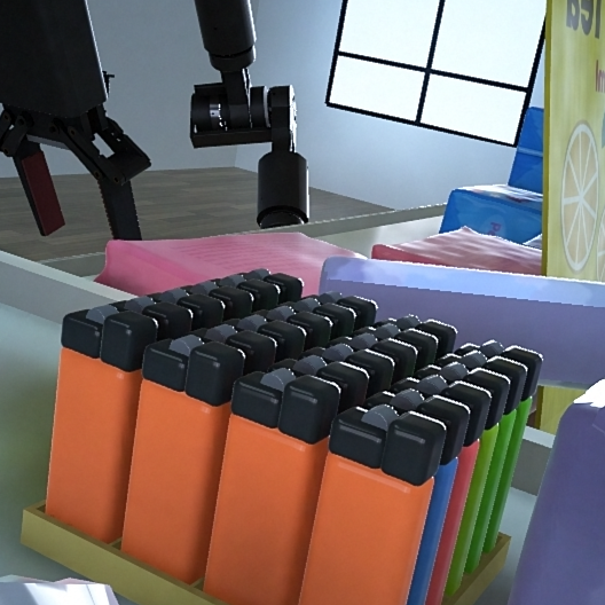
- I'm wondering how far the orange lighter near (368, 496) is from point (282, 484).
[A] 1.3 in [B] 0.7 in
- [B] 0.7 in
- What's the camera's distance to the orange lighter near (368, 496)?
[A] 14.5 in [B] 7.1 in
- [B] 7.1 in
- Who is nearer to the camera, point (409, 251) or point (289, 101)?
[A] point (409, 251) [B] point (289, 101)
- [A] point (409, 251)
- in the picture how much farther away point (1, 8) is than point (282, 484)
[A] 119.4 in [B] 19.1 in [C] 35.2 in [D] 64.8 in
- [B] 19.1 in
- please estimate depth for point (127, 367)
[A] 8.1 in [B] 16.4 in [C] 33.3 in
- [A] 8.1 in
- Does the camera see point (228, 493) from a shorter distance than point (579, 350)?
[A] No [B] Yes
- [B] Yes
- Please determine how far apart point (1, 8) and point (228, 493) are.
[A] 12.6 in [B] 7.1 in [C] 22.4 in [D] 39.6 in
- [C] 22.4 in
